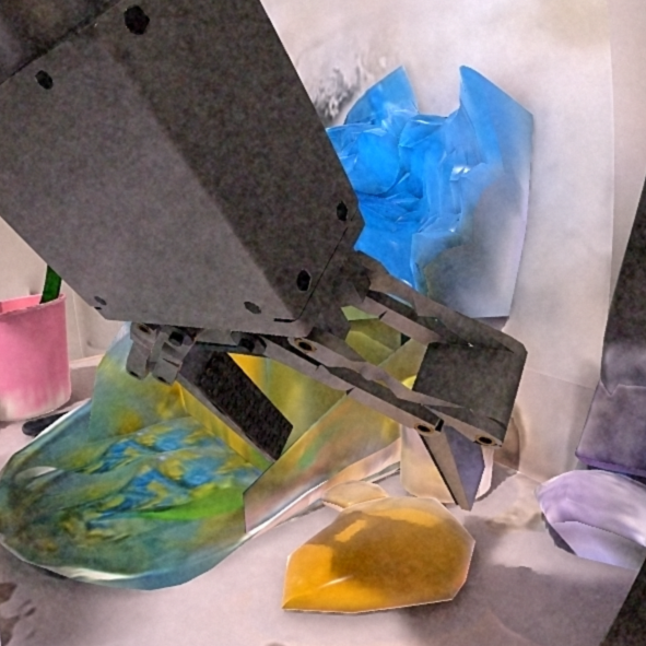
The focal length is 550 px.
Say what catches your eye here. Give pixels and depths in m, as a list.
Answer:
- pink scoop (39, 379): 0.587 m
- purple packet (642, 420): 0.290 m

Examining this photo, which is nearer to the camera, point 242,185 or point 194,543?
point 242,185

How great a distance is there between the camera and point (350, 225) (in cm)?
13.8

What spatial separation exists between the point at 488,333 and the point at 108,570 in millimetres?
275

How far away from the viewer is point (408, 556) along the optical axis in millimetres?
270

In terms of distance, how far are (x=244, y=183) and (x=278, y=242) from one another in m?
0.016

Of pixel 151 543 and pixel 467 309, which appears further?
pixel 467 309

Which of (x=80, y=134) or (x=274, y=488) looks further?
(x=274, y=488)

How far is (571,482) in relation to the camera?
0.287 meters

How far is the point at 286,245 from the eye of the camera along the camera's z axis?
11.6 centimetres

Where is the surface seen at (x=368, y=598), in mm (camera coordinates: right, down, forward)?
(23, 141, 257)

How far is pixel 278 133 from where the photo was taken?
0.362 ft

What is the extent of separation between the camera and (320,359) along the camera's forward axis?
0.142 metres

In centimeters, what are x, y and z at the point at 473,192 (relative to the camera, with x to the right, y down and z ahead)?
(10.4, -9.3, 37.0)

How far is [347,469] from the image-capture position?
1.259 feet

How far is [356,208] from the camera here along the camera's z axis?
0.458 feet
